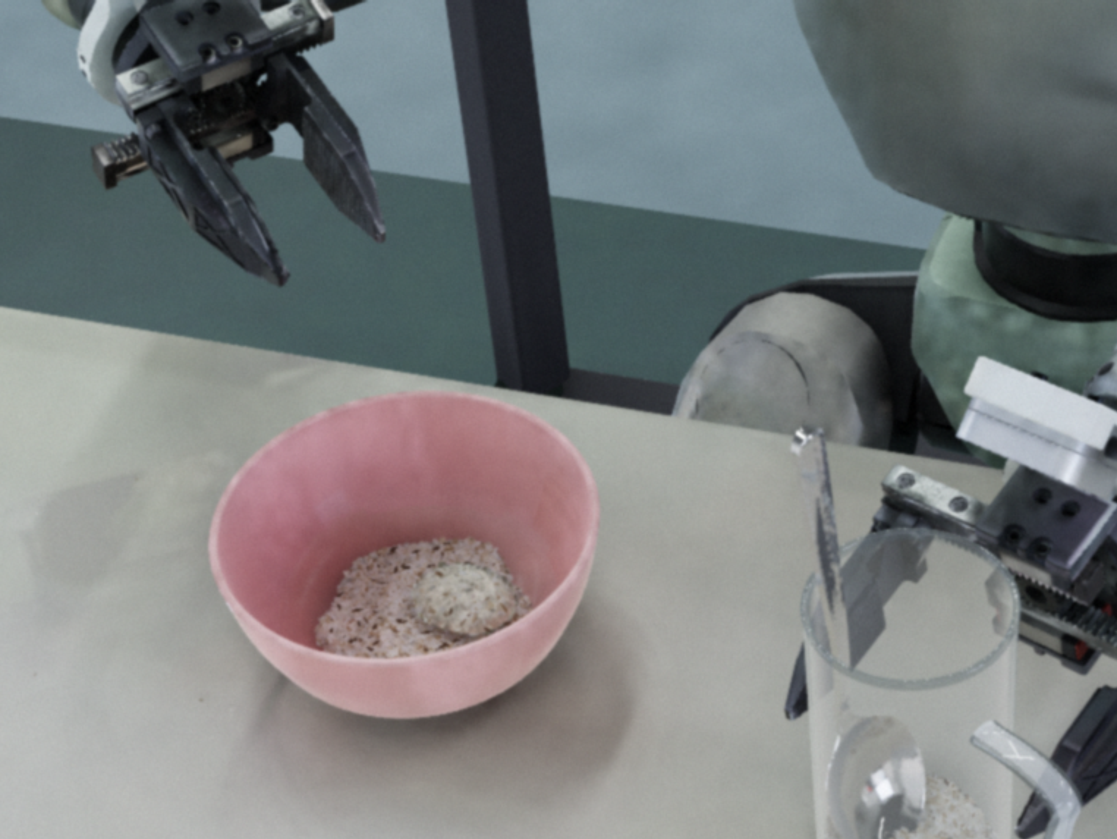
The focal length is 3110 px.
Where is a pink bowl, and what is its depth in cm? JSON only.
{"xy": [534, 515], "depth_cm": 110.4}
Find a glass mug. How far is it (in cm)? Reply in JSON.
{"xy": [944, 803], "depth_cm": 93.3}
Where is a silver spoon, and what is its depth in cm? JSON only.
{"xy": [815, 477], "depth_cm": 89.5}
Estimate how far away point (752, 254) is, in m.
2.445
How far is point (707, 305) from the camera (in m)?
2.406
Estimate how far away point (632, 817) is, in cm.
103.3
